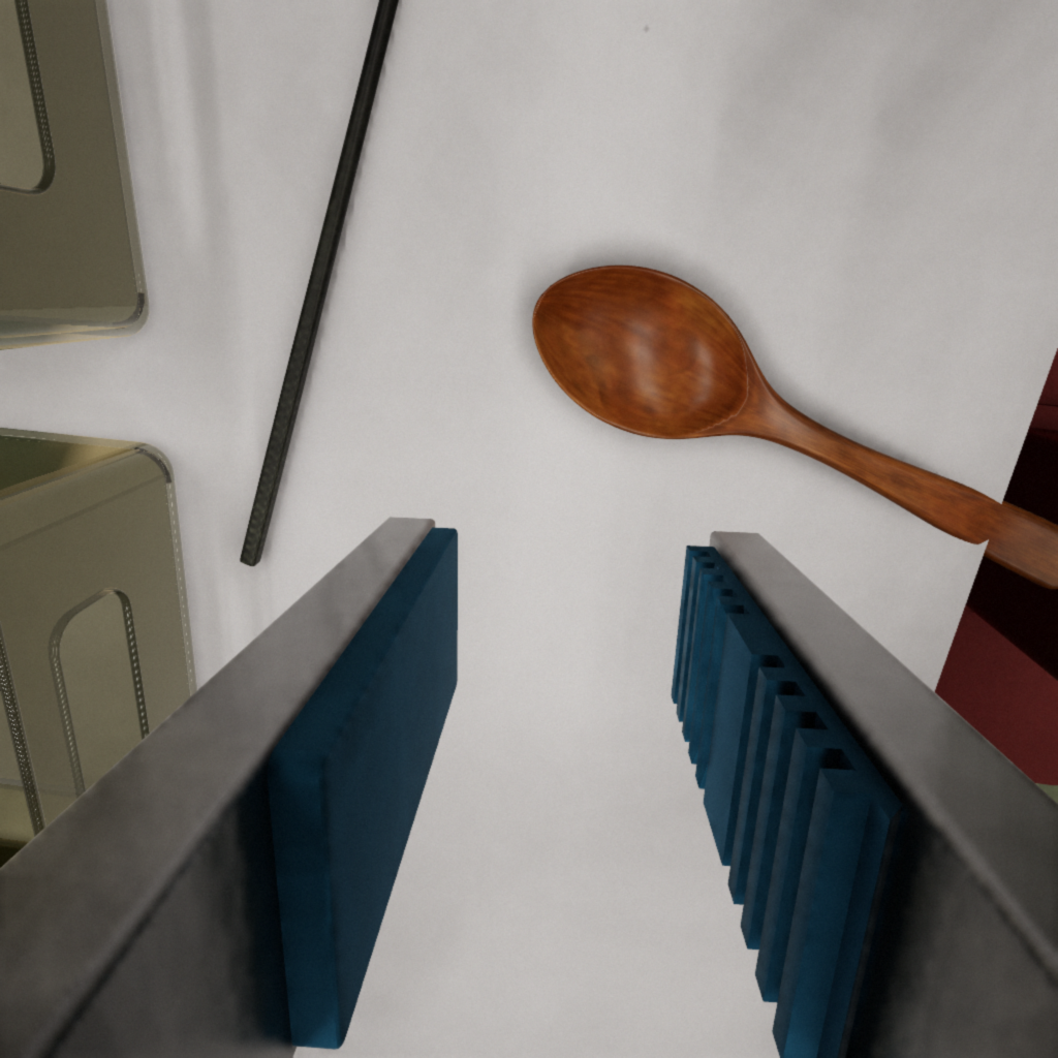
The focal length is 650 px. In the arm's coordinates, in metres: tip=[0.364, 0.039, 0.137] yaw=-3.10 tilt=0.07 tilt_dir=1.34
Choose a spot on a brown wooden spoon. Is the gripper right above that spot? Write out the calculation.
Brown wooden spoon: at (665, 363)
Going straight down, the gripper lands at: (575, 421)
Error right in the picture ≈ 0.026 m
Error up in the picture ≈ 0.019 m
Picture right, in the arm's axes = (cos(yaw), sin(yaw)) = (cos(-3.10), sin(-3.10)) = (-0.999, -0.042)
Picture up, in the arm's axes = (-sin(yaw), cos(yaw)) = (0.042, -0.999)
Move = error right × picture right + error up × picture up = 0.026 × (-0.999, -0.042) + 0.019 × (0.042, -0.999) = (-0.025, -0.020) m
Target = tip + move = (0.364, 0.039) + (-0.025, -0.020) = (0.339, 0.019) m
Length of the move = √((-0.025)² + (-0.020)²) = 0.032 m
Lined up (within 0.02 m)? 0.032 ≥ 0.02, so no
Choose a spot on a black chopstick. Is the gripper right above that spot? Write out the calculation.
Black chopstick: at (290, 401)
Going straight down, the gripper lands at: (575, 421)
Error right in the picture ≈ -0.088 m
Error up in the picture ≈ 0.004 m
Picture right, in the arm's axes = (cos(yaw), sin(yaw)) = (cos(-3.10), sin(-3.10)) = (-0.999, -0.042)
Picture up, in the arm's axes = (-sin(yaw), cos(yaw)) = (0.042, -0.999)
Move = error right × picture right + error up × picture up = -0.088 × (-0.999, -0.042) + 0.004 × (0.042, -0.999) = (0.088, 0.000) m
Target = tip + move = (0.364, 0.039) + (0.088, 0.000) = (0.452, 0.039) m
Length of the move = √(0.088² + 0.000²) = 0.088 m
Lined up (within 0.02 m)? 0.088 ≥ 0.02, so no
